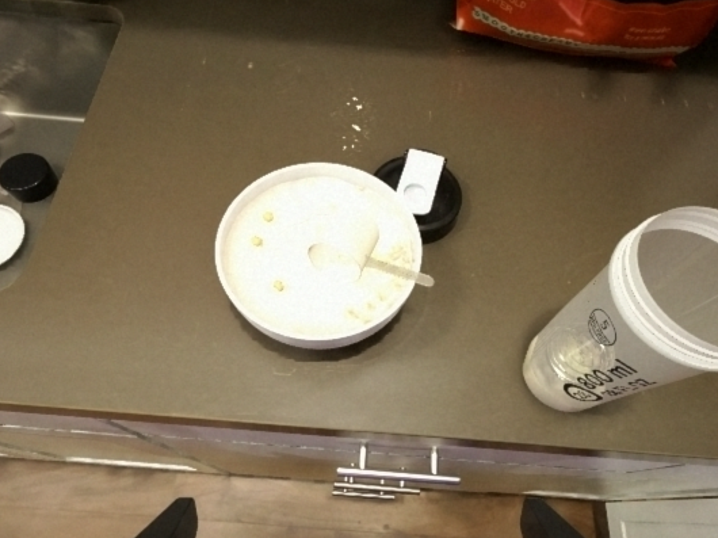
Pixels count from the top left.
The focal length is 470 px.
Depth-wise, along the approach, the open blender bottle at pixel x=673, y=264 lies in front of the fingers by 204 mm.
Distance from the fingertips to the white plastic scoop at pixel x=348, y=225: 269 mm.
Of point x=589, y=241 and point x=254, y=354, the one with less distance to the fingertips is point x=254, y=354.
Seen from the wrist camera, the open blender bottle at pixel x=673, y=264 is offset from the fingertips by 210 mm to the right.
Centering the claw on the powder at pixel x=323, y=195 means moving it 28 mm to the left and 27 mm up.
The remaining forward travel before the fingers are even with the powder at pixel x=323, y=195 is 327 mm.
